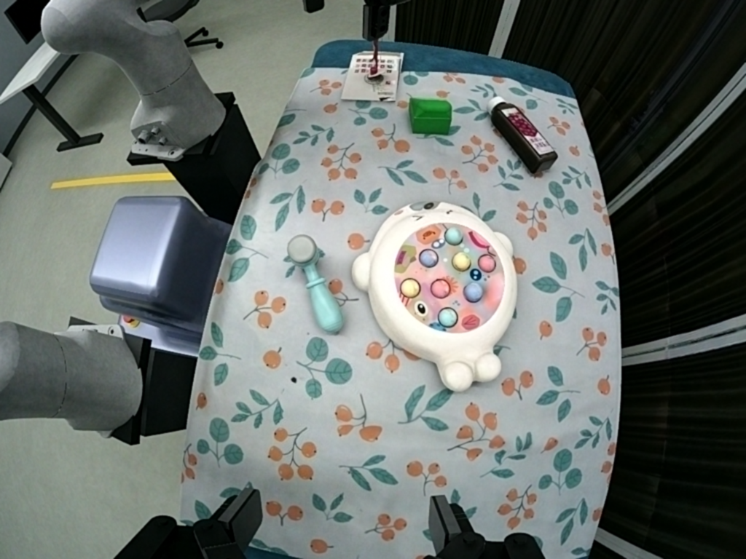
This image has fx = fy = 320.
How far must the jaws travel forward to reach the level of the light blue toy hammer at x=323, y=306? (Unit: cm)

25

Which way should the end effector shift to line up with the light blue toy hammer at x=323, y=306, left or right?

left

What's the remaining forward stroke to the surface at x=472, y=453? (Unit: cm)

25

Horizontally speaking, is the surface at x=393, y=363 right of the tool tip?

Yes.

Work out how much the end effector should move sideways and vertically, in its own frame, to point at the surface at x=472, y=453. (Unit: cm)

right 15; down 8

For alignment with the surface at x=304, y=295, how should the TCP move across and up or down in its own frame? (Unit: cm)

left 8; up 14

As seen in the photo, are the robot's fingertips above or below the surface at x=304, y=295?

Below.

